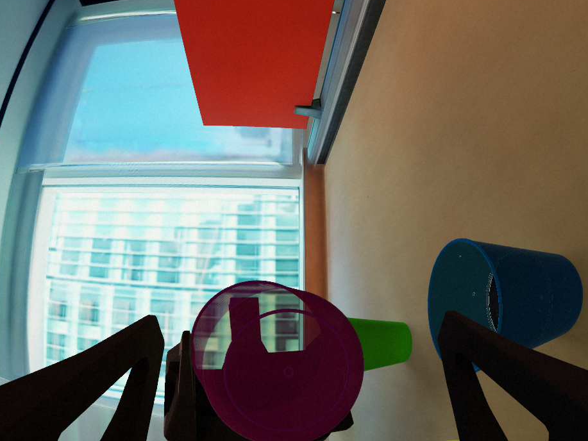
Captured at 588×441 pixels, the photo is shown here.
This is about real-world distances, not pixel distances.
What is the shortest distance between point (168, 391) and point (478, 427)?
18.7cm

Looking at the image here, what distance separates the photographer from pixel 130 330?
8.9cm

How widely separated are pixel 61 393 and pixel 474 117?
1.110 ft

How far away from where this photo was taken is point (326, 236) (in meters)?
1.065

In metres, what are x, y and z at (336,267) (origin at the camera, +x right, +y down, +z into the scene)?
(0.113, 0.124, 0.885)

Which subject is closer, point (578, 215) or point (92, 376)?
point (92, 376)

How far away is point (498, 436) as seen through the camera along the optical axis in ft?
0.247

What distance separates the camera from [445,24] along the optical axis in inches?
12.10

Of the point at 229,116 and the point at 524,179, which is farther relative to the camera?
the point at 229,116

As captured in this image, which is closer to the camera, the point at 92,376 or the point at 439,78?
the point at 92,376

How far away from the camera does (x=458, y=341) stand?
0.093 m

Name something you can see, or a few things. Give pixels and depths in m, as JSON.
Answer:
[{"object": "purple plastic cup", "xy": [292, 384], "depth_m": 0.101}]

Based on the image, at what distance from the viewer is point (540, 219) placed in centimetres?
19.6

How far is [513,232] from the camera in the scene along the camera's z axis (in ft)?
0.743

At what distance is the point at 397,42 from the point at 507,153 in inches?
12.11

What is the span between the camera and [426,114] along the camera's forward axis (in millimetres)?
377

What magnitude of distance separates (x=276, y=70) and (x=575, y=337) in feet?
2.460

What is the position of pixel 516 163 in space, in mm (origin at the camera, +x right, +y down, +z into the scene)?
(171, -43, 222)
